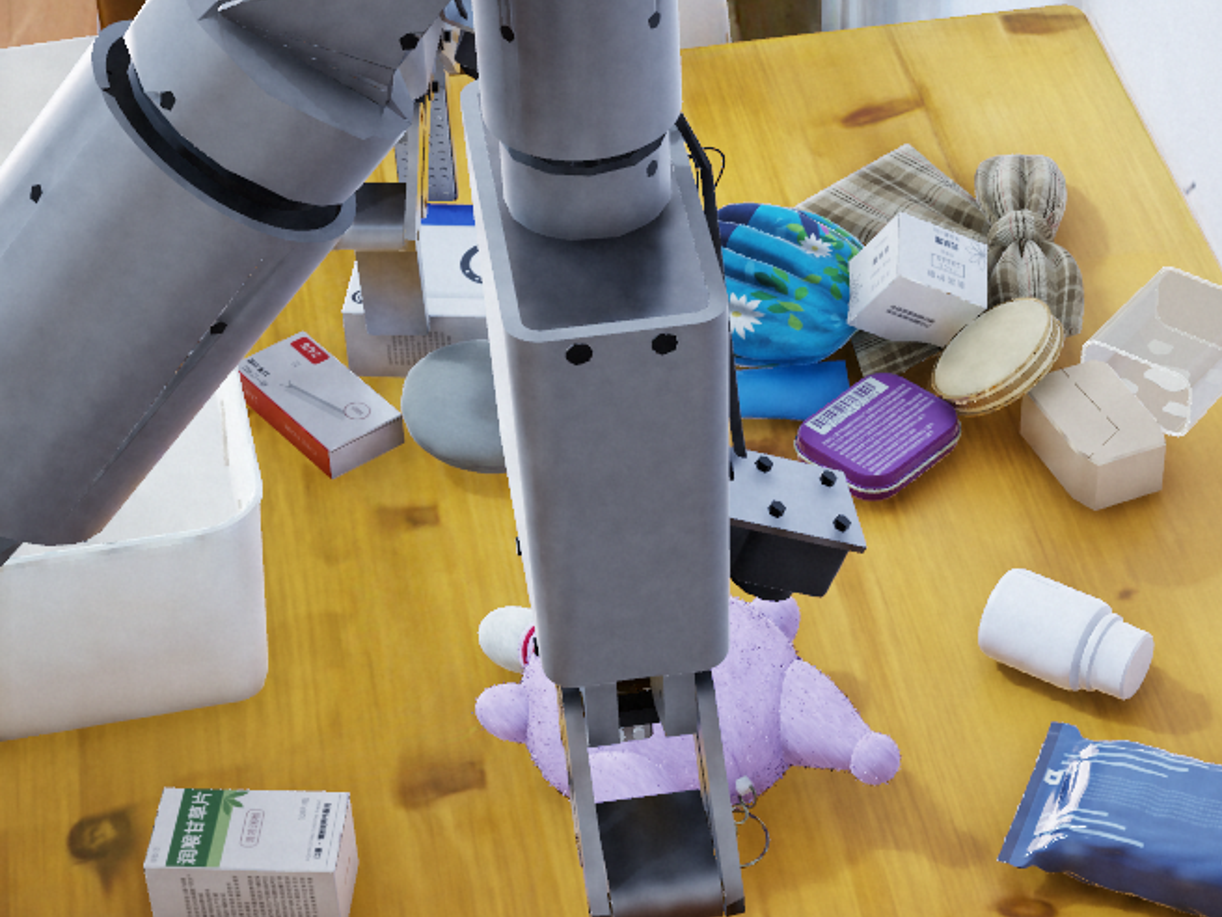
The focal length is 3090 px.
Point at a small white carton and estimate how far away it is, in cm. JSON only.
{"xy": [885, 295], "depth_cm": 117.7}
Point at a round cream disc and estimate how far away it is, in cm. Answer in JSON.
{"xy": [1010, 349], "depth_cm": 115.2}
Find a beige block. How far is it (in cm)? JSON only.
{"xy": [1092, 435], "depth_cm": 113.7}
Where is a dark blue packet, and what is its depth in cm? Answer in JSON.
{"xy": [1120, 800], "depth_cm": 99.3}
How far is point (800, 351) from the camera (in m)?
1.185
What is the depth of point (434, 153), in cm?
122.9
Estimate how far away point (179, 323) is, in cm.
55.9
